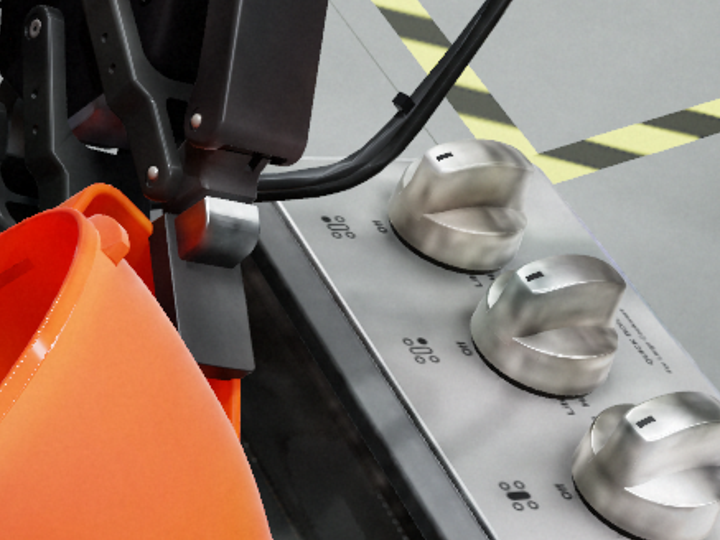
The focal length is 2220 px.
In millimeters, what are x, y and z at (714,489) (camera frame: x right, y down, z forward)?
(114, 71, 719)

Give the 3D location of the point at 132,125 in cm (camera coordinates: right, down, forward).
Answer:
(-5.3, -3.4, 51.9)

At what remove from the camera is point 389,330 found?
76.7 centimetres

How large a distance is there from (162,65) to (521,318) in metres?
0.26

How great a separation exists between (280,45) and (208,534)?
0.13 m

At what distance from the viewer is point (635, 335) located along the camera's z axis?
0.81 meters

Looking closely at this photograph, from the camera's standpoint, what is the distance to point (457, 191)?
80.2cm

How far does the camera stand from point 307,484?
75.4cm

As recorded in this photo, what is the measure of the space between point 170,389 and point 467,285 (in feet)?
1.26

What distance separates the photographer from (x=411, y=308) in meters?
0.78

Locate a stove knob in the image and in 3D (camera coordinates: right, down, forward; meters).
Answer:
[674,458], at (0.100, 0.060, 0.713)

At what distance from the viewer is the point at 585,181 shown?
2.31 metres

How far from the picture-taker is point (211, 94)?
49.8cm

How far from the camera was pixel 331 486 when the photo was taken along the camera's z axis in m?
0.74
